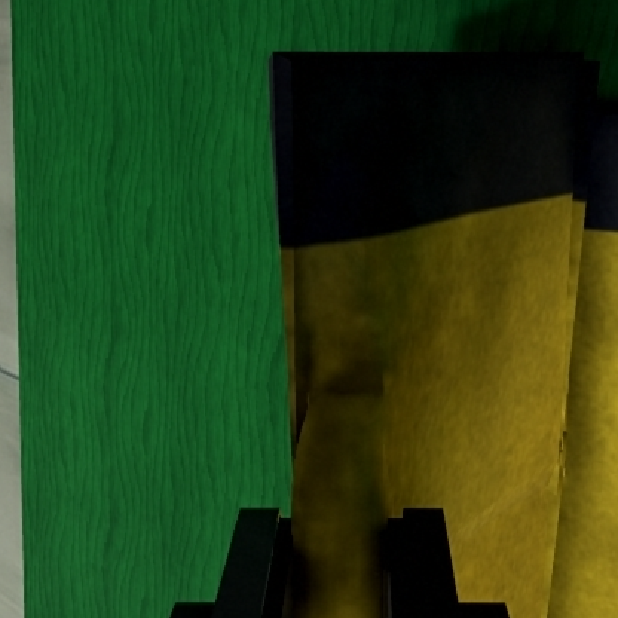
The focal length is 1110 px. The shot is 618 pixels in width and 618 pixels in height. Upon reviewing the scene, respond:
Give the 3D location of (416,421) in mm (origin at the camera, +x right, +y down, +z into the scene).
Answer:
(15, 16, 159)

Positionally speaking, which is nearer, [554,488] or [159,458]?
[554,488]

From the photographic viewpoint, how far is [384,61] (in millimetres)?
153

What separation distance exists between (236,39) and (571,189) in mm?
137

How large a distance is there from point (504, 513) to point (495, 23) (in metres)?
0.110

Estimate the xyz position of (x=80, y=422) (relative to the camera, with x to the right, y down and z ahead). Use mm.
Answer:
(-78, 39, 383)

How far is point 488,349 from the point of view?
0.183 meters

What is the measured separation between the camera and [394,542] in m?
0.133

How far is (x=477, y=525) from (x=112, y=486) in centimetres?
20.7

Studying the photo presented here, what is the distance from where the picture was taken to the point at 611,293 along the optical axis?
22.5cm

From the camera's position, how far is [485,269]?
0.178 meters

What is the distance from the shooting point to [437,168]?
0.540 ft

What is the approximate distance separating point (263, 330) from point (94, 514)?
0.375ft

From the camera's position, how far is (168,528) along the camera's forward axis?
353 mm

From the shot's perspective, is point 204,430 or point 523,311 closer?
point 523,311

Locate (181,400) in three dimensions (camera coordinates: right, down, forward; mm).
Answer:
(-39, 28, 341)

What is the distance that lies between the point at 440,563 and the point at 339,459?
0.018 metres

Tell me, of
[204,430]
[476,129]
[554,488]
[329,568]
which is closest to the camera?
[329,568]

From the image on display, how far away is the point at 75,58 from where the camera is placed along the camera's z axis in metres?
0.363

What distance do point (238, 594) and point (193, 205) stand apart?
219 mm

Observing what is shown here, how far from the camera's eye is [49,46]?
0.373 metres

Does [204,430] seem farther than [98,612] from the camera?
No

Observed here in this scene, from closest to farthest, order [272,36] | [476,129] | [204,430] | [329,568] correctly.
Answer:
1. [329,568]
2. [476,129]
3. [272,36]
4. [204,430]
